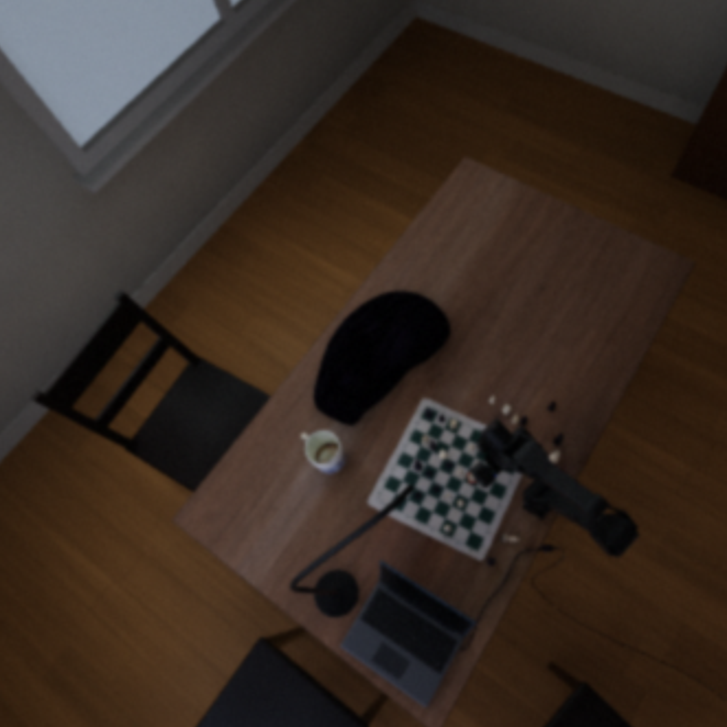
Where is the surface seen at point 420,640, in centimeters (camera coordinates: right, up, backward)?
(14.8, -70.4, -130.7)

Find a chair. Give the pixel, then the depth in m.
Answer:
(198, 435), 1.970 m

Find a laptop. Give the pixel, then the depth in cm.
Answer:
(424, 649), 129.7 cm

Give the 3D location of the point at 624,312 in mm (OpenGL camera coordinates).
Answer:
(815, 155, -1616)

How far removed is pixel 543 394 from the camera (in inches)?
60.91

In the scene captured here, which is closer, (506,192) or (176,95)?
(506,192)

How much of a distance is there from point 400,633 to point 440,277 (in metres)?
1.080

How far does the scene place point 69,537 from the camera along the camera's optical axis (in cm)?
237.0

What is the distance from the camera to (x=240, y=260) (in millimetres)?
2862

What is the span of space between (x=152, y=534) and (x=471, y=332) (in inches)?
63.82

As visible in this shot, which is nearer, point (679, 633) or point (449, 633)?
point (449, 633)

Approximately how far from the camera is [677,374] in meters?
2.250

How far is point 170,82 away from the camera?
2.312 meters

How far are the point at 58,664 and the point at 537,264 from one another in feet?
7.791

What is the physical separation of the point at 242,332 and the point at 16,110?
3.786 feet

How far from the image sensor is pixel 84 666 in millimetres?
2132

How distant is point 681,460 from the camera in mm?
2096

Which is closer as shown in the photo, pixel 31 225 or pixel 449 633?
pixel 449 633

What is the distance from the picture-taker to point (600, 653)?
185.3cm
